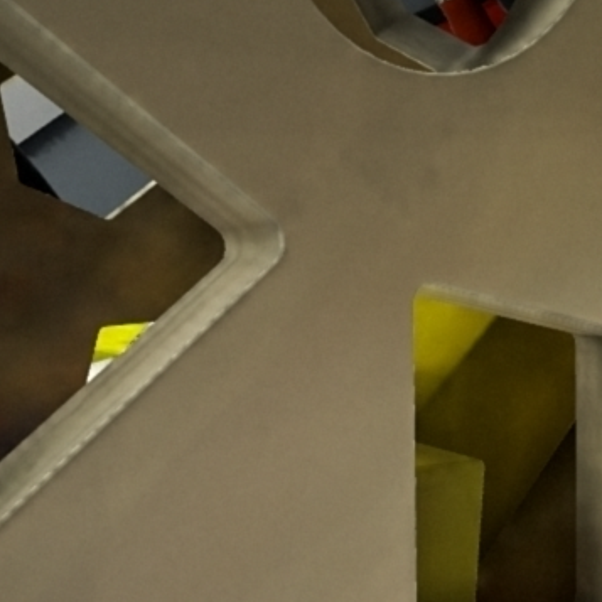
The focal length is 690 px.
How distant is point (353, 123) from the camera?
2.19 inches

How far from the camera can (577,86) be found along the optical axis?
0.230 feet

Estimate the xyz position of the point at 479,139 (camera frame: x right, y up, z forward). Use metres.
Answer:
(0.017, 0.015, 0.063)

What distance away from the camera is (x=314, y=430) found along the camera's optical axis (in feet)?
0.178

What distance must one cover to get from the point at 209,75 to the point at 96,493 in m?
0.030

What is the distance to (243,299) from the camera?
0.167 ft

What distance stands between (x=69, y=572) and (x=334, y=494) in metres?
0.021

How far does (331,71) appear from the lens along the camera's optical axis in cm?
5.4

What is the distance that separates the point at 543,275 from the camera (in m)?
0.068

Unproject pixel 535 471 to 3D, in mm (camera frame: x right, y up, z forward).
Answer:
(41, -30, 117)

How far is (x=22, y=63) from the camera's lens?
5.0 cm

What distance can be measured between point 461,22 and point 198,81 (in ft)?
1.237

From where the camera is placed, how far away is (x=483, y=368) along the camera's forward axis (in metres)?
0.110

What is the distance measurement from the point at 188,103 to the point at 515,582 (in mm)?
90

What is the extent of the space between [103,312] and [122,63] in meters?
0.136

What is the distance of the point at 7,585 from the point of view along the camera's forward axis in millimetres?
43

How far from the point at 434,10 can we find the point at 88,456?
186.9cm

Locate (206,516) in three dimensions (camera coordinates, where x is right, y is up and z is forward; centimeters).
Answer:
(-0.7, -1.6, 5.0)
